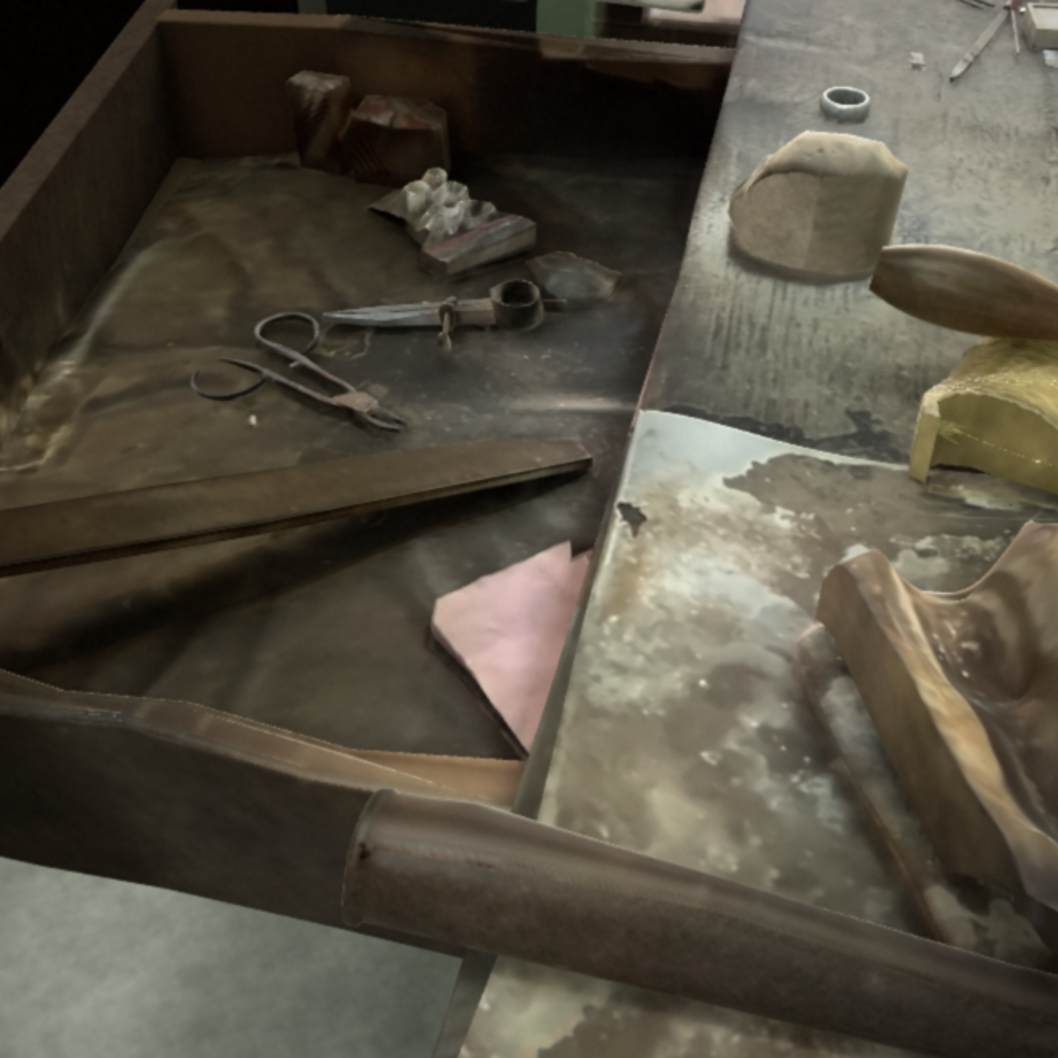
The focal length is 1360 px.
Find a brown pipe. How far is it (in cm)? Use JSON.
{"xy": [512, 909], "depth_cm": 26.8}
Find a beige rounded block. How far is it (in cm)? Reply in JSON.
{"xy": [844, 200], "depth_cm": 46.0}
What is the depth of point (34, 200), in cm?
62.9
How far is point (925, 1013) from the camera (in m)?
0.25
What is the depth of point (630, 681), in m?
0.34
